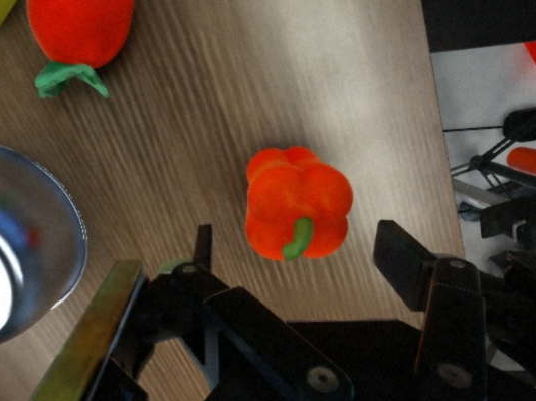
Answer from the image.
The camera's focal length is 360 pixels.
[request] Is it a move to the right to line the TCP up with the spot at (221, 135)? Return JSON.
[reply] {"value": false}
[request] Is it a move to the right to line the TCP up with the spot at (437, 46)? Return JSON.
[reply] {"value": true}
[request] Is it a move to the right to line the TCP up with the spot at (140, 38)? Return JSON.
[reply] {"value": false}
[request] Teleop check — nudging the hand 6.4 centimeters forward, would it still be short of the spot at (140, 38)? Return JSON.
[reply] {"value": false}
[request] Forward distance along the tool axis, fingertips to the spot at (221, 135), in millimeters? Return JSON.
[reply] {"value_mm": 40}
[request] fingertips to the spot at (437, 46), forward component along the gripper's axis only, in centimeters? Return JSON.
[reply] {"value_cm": 31.2}
